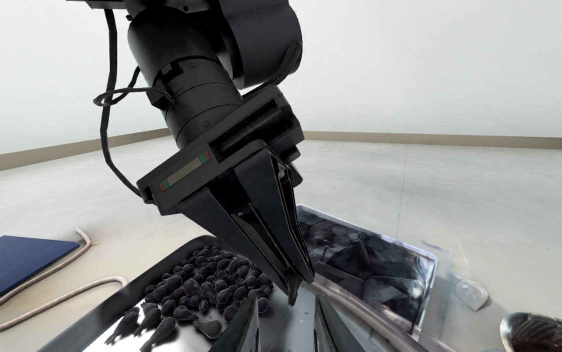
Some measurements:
[request] Work out which of the surface at (233, 52) and the blue mat located at (14, 263) is closer to the camera.
[reply] surface at (233, 52)
[request] Say which is more distant from the camera: the surface at (235, 133) or the surface at (300, 233).
[reply] surface at (300, 233)
[request] Estimate the real-world distance between the blue mat located at (14, 263) and the black glossy scrap located at (380, 251). Report lengths in millimetres. Leave out the unit.
[reply] 847
